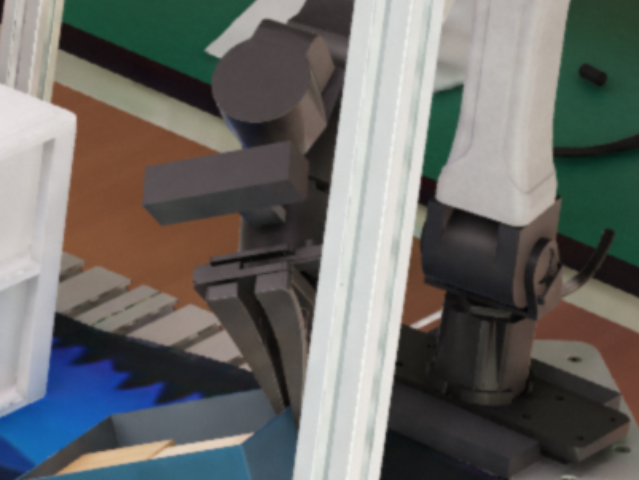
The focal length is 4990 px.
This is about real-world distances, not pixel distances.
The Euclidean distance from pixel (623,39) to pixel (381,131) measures 1.80 metres.
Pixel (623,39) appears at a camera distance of 4.00 metres.
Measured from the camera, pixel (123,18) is 3.90 metres away.
